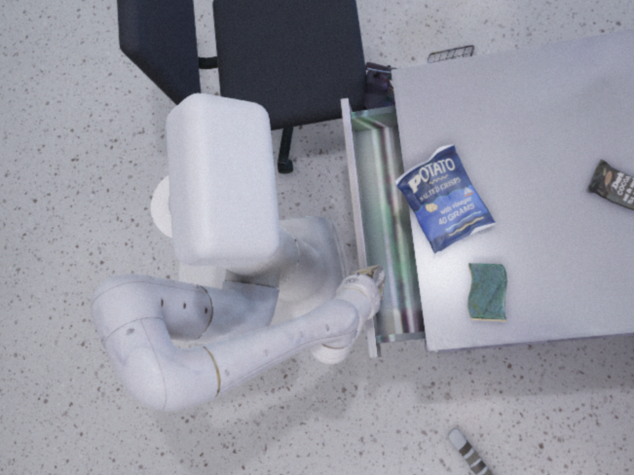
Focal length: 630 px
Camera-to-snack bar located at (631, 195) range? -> 1.24 m or so.
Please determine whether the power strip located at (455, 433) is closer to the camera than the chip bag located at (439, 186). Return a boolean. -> false
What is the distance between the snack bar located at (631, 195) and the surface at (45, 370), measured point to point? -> 2.01 m
